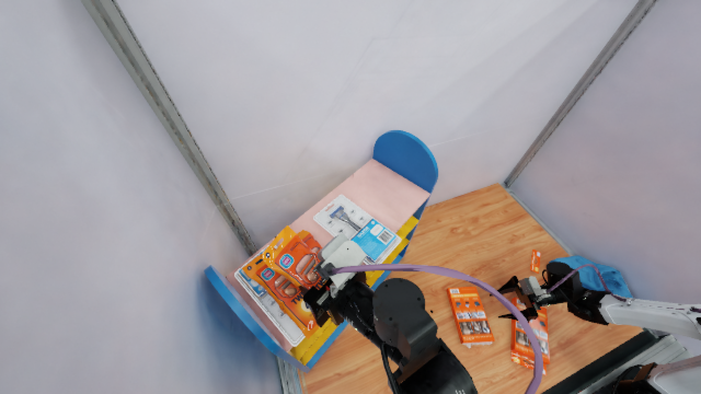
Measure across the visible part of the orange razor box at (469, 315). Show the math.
True size ≈ 11.0 cm
Endpoints: (454, 320), (484, 311)
Size in the image = √((484 - 454)² + (320 - 311)²) = 31 px
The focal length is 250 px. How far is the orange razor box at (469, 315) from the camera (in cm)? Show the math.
Distance from the camera = focal length × true size / size in the image = 250 × 11.0 / 31 = 88.7 cm
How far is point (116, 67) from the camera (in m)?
0.349
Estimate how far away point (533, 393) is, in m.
0.234
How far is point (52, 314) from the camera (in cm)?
17.1
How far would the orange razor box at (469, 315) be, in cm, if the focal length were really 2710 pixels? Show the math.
Distance from the camera = focal length × true size / size in the image = 2710 × 11.0 / 31 = 961.6 cm
